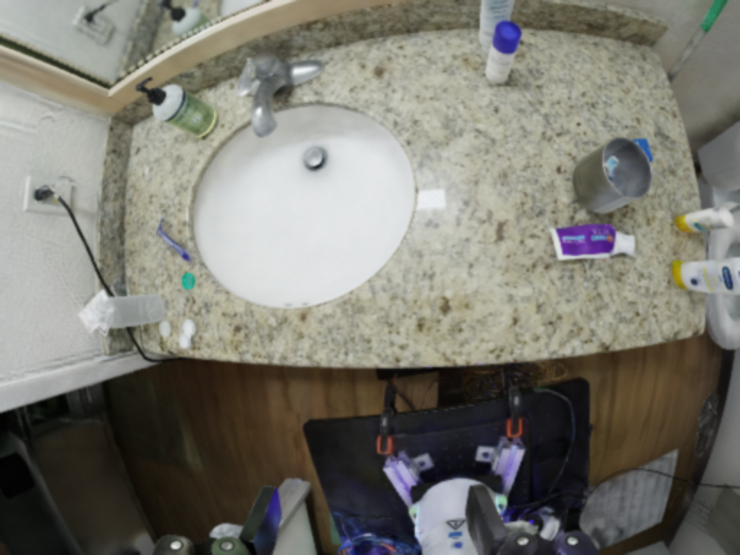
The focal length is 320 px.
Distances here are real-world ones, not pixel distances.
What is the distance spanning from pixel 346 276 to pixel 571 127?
455 millimetres

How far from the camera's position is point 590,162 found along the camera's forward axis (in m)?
0.318

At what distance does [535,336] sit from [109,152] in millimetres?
920

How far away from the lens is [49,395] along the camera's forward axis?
35.8 cm

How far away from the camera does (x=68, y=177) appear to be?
0.432 metres

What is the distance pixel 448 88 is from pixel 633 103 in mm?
335

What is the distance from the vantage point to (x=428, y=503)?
0.462m

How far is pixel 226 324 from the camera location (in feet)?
1.714

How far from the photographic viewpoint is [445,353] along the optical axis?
44.3cm

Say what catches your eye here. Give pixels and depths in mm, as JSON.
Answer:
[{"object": "gray cup", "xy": [587, 179], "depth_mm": 331}, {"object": "tap", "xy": [285, 77], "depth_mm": 449}, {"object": "clear bottle", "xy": [129, 310], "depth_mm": 463}, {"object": "green stick", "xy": [669, 74], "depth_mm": 326}, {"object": "small white bottle", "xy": [497, 74], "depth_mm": 381}, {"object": "green soap dispenser", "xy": [200, 122], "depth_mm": 478}]

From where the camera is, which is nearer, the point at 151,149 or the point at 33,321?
the point at 33,321

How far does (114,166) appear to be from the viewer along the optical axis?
54.2 cm

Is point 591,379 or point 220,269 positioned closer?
point 220,269

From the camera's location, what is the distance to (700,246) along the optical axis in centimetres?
33.6

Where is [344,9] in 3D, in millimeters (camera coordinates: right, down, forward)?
(-39, -409, 366)

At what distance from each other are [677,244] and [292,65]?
719mm

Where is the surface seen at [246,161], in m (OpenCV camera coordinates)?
(-0.266, -0.250, 0.621)

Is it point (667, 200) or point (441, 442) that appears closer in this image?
point (667, 200)
